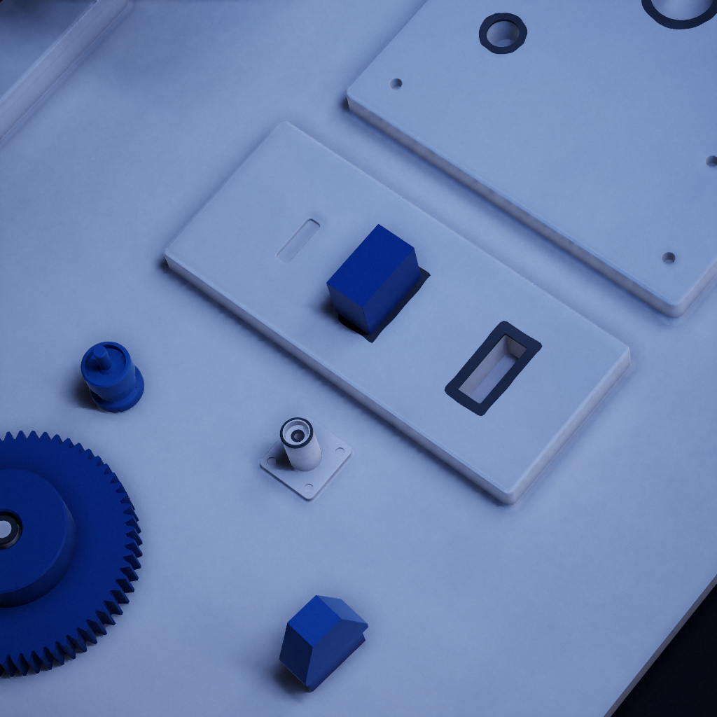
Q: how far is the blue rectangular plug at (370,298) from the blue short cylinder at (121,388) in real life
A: About 0.068 m
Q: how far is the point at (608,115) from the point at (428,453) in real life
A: About 0.103 m
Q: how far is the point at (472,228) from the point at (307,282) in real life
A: About 0.047 m
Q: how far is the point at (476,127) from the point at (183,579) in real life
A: About 0.143 m
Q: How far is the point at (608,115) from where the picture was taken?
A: About 0.669 m
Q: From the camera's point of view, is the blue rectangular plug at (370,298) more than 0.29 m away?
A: Yes
